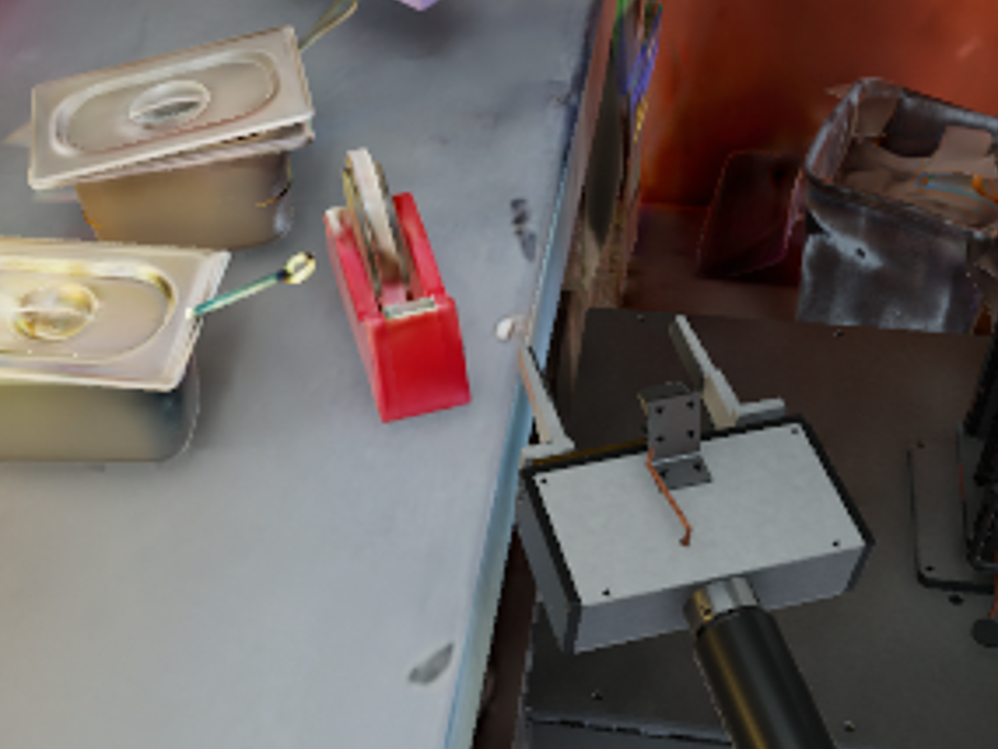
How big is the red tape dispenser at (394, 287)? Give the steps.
Real size ~ 16.7 cm
Edges: (350, 150), (434, 412)
Size in the image = sqrt((434 - 350)**2 + (412 - 150)**2) = 275 px
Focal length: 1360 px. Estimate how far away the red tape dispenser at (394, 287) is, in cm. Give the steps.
Depth = focal length * real size / size in the image = 1360 * 16.7 / 275 = 82.6 cm
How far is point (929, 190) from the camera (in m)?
1.736
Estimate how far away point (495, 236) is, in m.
0.924
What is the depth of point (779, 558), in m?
0.638
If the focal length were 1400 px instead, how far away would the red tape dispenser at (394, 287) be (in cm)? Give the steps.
Depth = focal length * real size / size in the image = 1400 * 16.7 / 275 = 85.0 cm
